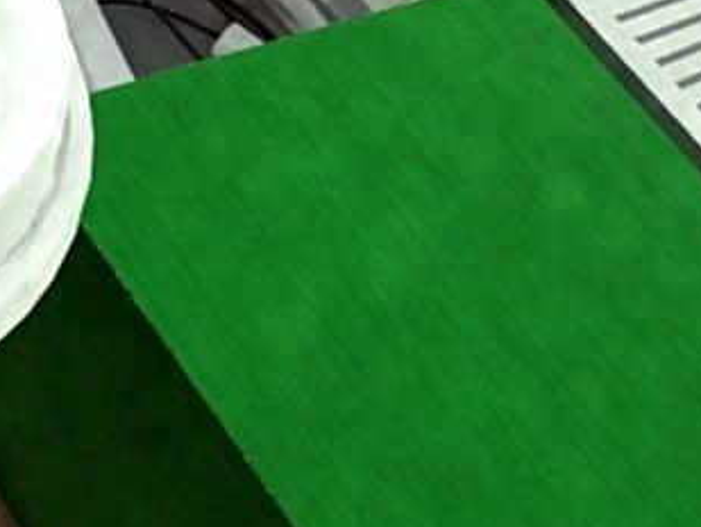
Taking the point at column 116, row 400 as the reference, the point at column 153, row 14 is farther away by 155.3 centimetres.
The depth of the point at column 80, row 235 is 27.7 centimetres.
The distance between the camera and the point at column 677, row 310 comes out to 35.0 centimetres.
